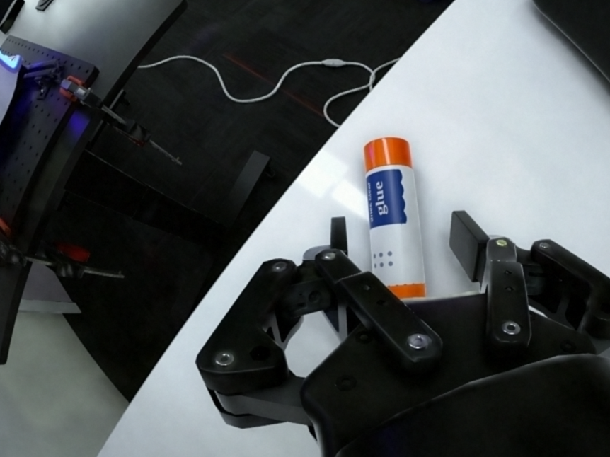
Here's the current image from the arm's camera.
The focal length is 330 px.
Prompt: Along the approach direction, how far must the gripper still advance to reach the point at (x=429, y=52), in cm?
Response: 9.0cm more.

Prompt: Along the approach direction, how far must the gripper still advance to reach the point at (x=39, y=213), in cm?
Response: 11.2cm more.

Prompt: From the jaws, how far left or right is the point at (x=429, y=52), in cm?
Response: About 3.7cm right.

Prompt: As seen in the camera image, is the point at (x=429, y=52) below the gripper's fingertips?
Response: No.

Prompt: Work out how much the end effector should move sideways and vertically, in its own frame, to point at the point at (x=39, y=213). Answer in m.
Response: It's 0.399m left and 0.038m down in the gripper's frame.

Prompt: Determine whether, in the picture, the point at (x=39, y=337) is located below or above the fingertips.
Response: The point at (x=39, y=337) appears below the fingertips in the picture.

